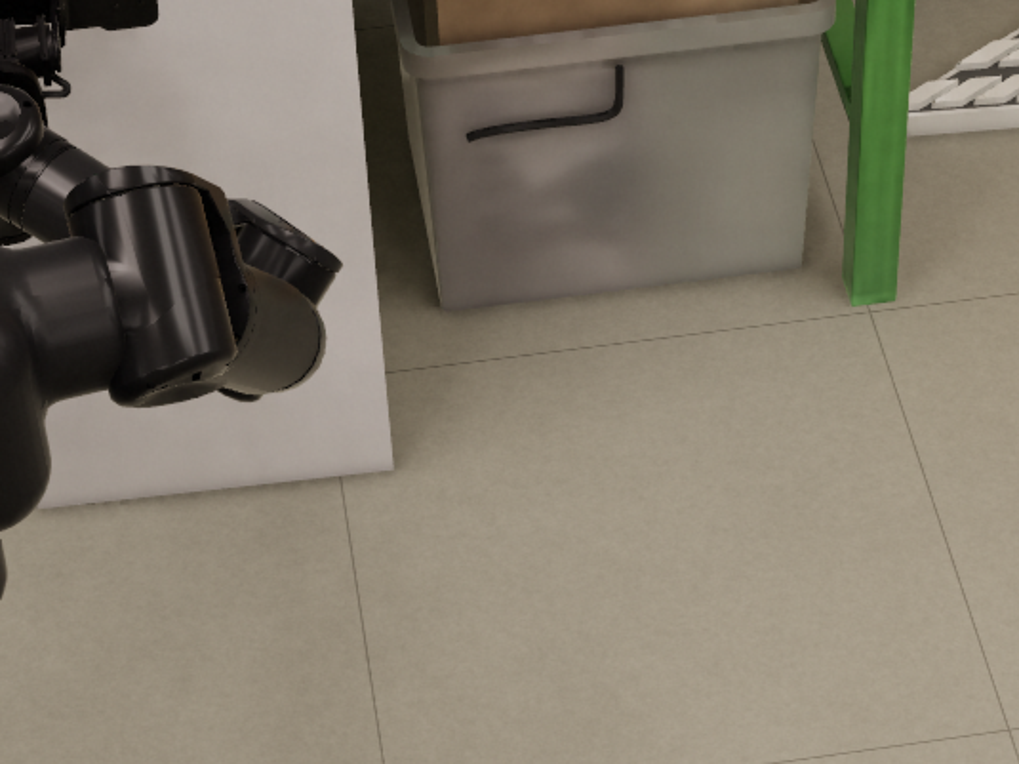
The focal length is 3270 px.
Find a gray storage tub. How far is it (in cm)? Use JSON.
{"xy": [679, 191], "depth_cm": 353.2}
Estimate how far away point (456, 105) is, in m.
3.39
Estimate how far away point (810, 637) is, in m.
3.25
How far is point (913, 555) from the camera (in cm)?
332.8
